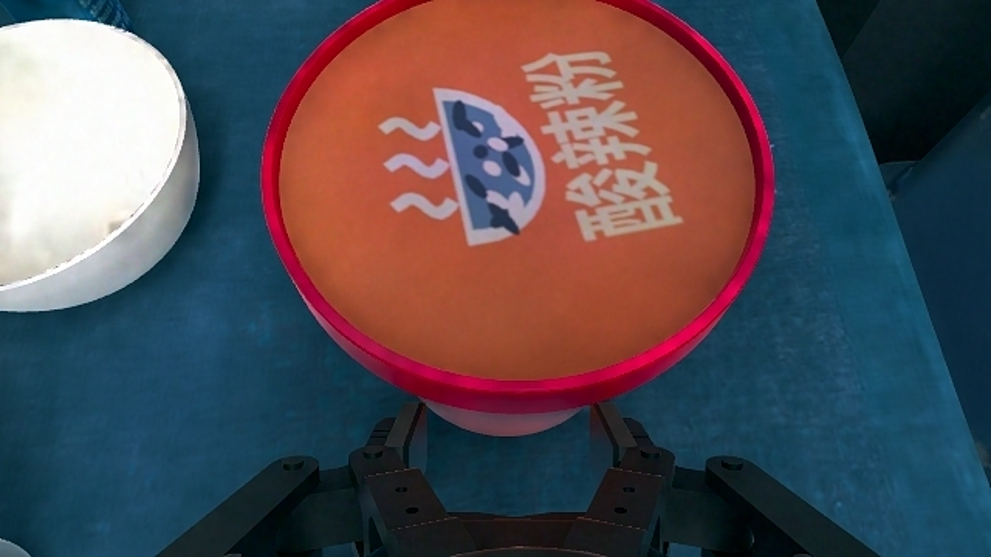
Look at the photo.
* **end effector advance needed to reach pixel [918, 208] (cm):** 23.7
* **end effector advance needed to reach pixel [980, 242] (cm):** 18.1
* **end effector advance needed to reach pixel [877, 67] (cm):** 27.7
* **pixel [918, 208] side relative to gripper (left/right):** right
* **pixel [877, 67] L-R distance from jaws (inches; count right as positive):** 10.3
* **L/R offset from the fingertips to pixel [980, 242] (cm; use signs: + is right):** 27.7
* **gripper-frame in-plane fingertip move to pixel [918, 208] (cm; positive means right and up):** 27.5, 6.0
